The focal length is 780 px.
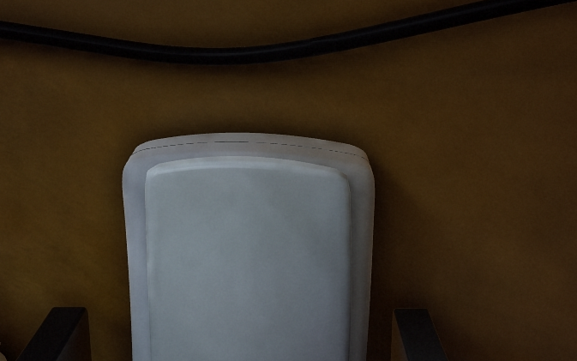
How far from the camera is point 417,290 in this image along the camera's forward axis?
17.4 centimetres

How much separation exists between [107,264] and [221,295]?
4.0cm

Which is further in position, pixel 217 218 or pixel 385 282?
pixel 385 282

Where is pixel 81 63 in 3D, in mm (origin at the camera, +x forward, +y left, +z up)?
(160, 43, 24)

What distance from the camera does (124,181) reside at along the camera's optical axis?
0.147 m

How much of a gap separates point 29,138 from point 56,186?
0.038 ft

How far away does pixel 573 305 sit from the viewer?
175 millimetres

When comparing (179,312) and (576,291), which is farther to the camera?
(576,291)

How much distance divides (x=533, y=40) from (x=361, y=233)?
0.054 m

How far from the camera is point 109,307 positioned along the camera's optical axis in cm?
17.6

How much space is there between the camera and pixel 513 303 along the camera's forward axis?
0.575 feet

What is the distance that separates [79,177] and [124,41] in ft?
0.103

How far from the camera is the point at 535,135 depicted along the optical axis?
16.4 cm

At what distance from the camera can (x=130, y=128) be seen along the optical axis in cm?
16.4

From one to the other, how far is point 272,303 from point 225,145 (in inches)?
1.23

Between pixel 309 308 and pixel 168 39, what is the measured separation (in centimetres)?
6.1

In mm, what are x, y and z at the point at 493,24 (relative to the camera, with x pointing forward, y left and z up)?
(158, -41, 31)

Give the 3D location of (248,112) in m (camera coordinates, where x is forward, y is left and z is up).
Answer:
(0.163, 0.008, 0.014)

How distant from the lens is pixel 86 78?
0.529 ft

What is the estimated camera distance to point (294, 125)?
6.45 inches
